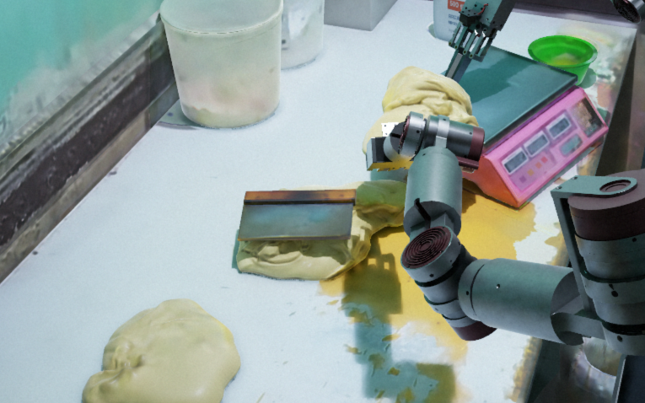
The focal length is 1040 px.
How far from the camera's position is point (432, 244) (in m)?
1.235

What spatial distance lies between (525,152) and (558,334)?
3.057ft

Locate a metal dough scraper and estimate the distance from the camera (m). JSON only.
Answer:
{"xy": [308, 208], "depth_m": 1.836}

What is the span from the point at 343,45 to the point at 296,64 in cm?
15.8

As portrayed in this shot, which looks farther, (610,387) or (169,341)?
(610,387)

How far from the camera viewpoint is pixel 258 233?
5.932 ft

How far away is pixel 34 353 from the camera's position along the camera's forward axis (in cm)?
167.0

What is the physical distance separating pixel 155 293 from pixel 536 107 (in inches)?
32.29

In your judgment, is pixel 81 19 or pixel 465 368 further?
pixel 81 19

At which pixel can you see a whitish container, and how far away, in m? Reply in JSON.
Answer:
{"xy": [234, 74], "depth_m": 2.131}

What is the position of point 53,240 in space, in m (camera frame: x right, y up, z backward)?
(-0.496, -0.072, -1.914)

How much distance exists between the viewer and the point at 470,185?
202.1cm

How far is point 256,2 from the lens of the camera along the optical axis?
7.114ft

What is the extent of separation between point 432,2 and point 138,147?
953 millimetres

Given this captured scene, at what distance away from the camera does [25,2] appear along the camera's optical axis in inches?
69.90

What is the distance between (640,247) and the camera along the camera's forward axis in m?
0.954

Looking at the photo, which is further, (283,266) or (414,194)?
(283,266)

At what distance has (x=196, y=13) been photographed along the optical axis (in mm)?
2134

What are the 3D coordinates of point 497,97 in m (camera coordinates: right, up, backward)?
(0.349, 0.207, -2.063)
